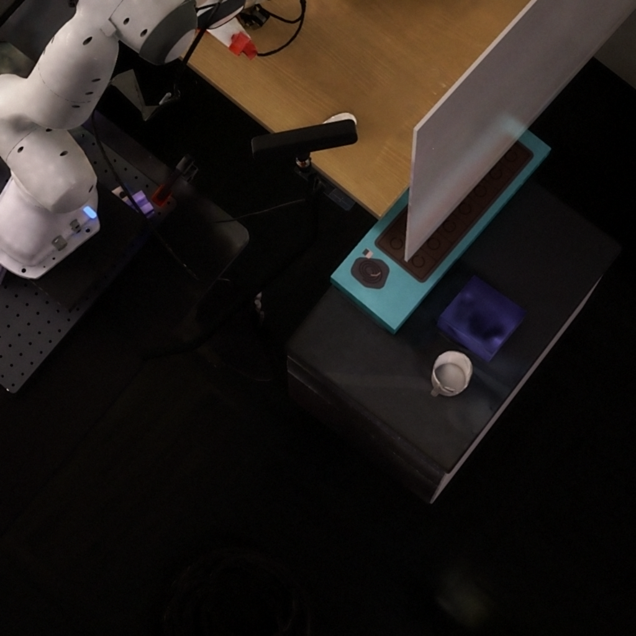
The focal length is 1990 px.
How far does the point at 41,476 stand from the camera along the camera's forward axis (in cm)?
352.3

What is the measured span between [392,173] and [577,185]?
877mm

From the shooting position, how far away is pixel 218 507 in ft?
13.913

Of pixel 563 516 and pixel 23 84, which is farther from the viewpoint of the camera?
pixel 563 516

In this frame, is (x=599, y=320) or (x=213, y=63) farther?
(x=599, y=320)

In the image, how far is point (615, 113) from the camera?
174.84 inches

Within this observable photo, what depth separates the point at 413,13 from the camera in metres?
3.711

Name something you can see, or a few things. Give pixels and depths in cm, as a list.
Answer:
- white mug (458, 371): 373.0 cm
- blue carton (481, 312): 367.6 cm

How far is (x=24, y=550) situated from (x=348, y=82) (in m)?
1.266

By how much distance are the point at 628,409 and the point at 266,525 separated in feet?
2.686

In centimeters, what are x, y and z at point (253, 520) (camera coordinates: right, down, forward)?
(-13.7, 43.0, 423.6)

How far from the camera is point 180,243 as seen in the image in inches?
142.39

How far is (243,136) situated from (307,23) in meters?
0.742

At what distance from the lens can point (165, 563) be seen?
4.213m

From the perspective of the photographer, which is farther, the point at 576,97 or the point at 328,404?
the point at 576,97

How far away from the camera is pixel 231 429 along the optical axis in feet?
14.031

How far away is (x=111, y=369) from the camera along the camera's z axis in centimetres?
356.5

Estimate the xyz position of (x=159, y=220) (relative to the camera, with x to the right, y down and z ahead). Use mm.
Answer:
(-286, -177, 3613)
